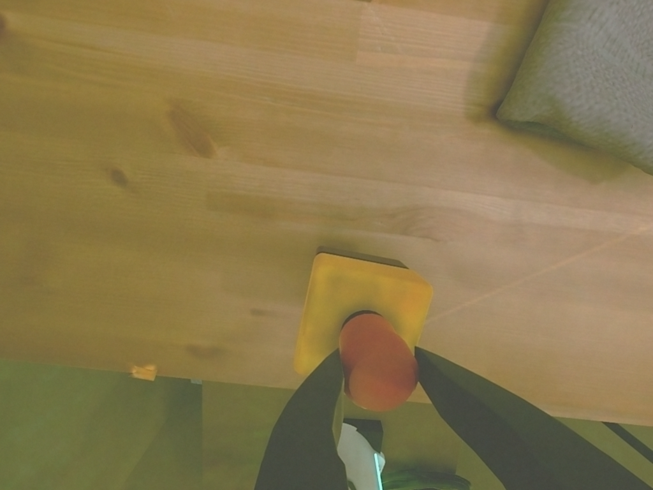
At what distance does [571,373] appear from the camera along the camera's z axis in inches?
11.37

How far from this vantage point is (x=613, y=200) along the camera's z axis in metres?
0.25

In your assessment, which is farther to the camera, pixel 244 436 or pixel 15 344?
pixel 244 436

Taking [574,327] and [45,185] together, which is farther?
[574,327]

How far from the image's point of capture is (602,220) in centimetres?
25.7

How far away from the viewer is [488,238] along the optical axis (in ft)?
0.85

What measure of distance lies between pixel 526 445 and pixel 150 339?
0.31m

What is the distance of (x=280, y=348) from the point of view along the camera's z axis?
0.28 metres

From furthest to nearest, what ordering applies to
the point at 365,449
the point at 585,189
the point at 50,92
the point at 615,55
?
the point at 365,449 → the point at 585,189 → the point at 50,92 → the point at 615,55

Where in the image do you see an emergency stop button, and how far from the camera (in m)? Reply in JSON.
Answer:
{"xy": [349, 291], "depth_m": 0.154}

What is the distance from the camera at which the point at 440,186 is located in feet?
0.81

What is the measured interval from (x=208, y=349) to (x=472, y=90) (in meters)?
0.35

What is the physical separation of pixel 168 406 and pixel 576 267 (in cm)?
117.1

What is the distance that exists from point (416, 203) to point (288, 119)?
140mm

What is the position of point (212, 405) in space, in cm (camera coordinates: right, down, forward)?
(-20.6, 28.9, 47.6)

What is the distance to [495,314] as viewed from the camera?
0.27 metres

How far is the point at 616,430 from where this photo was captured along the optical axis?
1.618 ft

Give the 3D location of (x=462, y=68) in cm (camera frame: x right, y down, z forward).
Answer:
(11.8, -15.3, 22.9)
